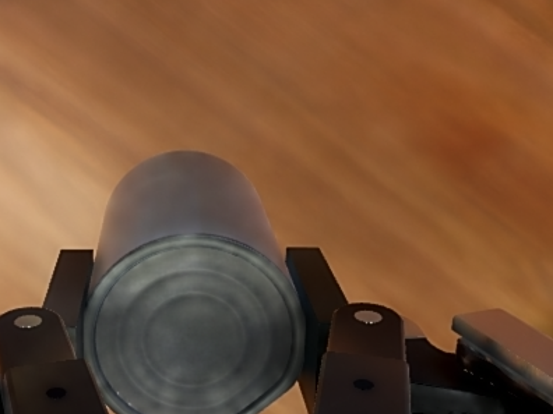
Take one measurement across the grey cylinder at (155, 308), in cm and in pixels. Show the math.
True size ~ 4.1 cm
Opposite edges: (83, 337), (284, 259)
Apparent size = sqrt((284 - 83)**2 + (337 - 259)**2) = 216 px
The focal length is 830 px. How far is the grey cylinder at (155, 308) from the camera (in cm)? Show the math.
Depth = focal length * true size / apparent size = 830 * 4.1 / 216 = 15.8 cm
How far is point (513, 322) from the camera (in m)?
0.131
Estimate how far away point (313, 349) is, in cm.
14.7
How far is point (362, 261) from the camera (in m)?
0.293
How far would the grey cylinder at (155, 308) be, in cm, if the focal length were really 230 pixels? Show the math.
Depth = focal length * true size / apparent size = 230 * 4.1 / 216 = 4.4 cm
